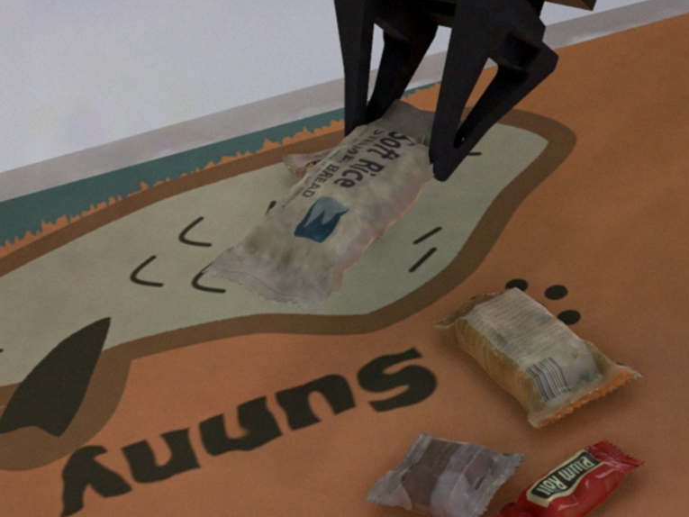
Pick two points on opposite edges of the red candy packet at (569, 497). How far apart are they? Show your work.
Actual size ≈ 2.4 cm
Edges: (548, 470), (584, 516)
Apparent size = √((584 - 548)² + (516 - 470)²) = 58 px
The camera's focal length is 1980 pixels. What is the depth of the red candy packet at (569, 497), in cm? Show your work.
Depth = focal length · actual size / apparent size = 1980 · 2.4 / 58 = 81.9 cm
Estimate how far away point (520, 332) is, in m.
0.844
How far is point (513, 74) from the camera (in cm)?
88.3
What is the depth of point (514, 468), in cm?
79.4
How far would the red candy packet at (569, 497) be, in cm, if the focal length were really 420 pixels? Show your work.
Depth = focal length · actual size / apparent size = 420 · 2.4 / 58 = 17.4 cm
